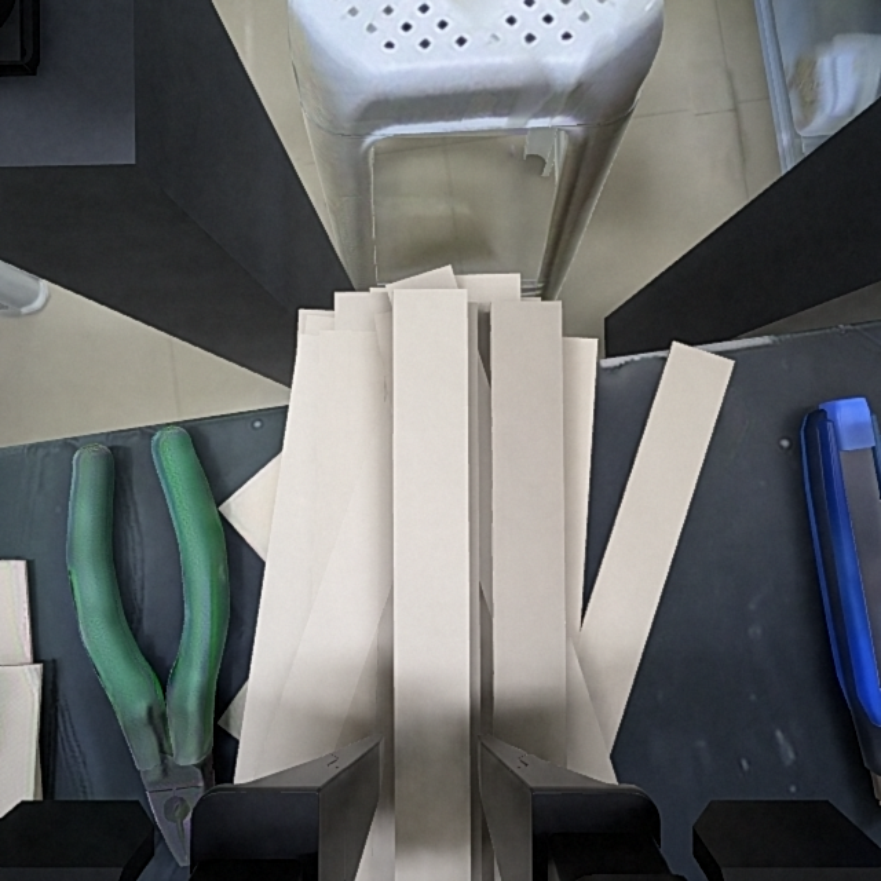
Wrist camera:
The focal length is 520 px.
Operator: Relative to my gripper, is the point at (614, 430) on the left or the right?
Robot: right
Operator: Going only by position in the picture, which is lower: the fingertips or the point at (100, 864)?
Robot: the point at (100, 864)
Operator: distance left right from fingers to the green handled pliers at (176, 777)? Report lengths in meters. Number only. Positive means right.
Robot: -0.096
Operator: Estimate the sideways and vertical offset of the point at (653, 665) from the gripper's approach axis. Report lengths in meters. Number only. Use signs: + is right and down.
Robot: 0.090, -0.018
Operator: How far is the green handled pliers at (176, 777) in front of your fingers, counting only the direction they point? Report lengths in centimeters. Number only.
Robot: 1.0
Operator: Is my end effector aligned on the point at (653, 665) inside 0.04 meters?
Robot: no
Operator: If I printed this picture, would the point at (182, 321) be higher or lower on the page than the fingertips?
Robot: higher
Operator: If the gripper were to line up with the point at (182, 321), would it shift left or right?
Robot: left
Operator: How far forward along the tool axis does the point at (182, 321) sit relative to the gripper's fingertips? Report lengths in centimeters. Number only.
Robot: 27.8
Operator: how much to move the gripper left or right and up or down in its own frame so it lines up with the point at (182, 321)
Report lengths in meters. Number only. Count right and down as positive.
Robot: -0.229, -0.220
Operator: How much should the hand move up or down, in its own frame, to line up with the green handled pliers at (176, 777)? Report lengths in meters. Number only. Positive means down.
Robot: 0.018
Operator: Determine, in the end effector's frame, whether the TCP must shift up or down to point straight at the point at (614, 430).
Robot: up
